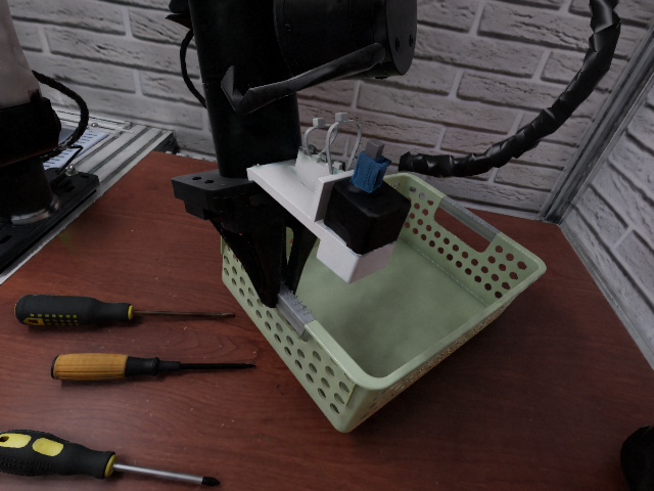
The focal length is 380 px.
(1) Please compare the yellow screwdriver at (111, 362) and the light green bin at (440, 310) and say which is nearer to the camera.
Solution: The yellow screwdriver
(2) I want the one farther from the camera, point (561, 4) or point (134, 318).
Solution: Point (561, 4)
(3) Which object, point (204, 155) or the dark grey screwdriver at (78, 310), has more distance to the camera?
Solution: Point (204, 155)
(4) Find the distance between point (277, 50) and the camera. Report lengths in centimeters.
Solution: ~22.0 cm
